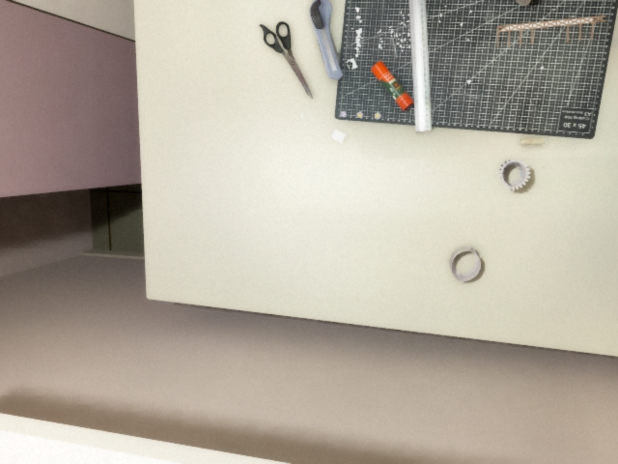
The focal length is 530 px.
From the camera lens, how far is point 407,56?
0.96 m

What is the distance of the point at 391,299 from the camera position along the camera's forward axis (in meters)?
1.03

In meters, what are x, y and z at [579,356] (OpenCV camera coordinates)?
(0.540, 0.247, 1.053)

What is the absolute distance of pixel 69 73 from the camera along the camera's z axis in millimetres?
1270

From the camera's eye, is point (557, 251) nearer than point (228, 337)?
Yes

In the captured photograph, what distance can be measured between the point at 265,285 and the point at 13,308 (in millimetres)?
705

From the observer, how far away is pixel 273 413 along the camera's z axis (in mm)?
824

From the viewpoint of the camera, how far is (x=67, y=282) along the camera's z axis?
1.62m

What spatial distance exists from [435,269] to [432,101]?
0.31m

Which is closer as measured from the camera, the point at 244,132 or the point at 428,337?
the point at 244,132

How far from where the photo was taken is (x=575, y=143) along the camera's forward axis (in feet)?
2.95

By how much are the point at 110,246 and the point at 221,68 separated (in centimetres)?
123.1

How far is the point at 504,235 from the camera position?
955 millimetres

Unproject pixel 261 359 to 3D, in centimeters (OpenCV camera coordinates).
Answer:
(-9.3, 24.6, 103.6)

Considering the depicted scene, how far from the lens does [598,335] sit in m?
0.93

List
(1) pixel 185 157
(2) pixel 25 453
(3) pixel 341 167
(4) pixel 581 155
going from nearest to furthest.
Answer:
(2) pixel 25 453, (4) pixel 581 155, (3) pixel 341 167, (1) pixel 185 157

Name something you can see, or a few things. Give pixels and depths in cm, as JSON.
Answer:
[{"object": "silver ruler", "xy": [420, 65], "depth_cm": 94.5}, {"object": "black handled scissors", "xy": [286, 40], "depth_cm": 100.9}, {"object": "large paper ring", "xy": [456, 273], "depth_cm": 98.8}, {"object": "black cutting mat", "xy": [521, 85], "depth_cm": 90.9}, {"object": "lavender utility knife", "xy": [323, 37], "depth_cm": 98.5}, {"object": "brown lattice strip", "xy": [575, 21], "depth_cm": 87.0}]

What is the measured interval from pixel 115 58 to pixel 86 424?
3.276 feet
